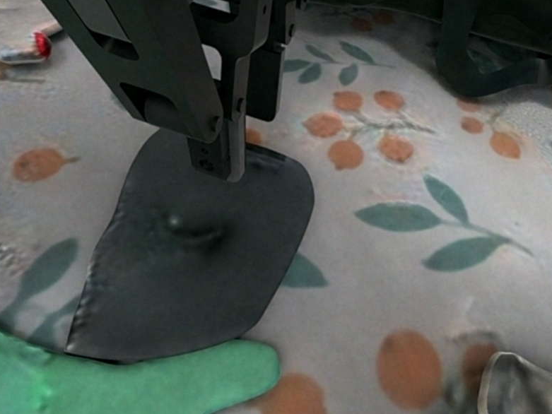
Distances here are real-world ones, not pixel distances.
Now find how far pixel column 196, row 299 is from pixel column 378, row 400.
8.0 cm.
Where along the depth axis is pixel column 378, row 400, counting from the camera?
13.3 cm.
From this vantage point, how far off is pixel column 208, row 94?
9.9 cm.
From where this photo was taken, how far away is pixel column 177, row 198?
17.6 cm.
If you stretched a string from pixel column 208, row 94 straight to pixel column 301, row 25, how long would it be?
21.1 cm.
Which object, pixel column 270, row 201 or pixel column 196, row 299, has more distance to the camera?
Pixel column 270, row 201.
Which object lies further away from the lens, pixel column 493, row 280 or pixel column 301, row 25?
Pixel column 301, row 25.
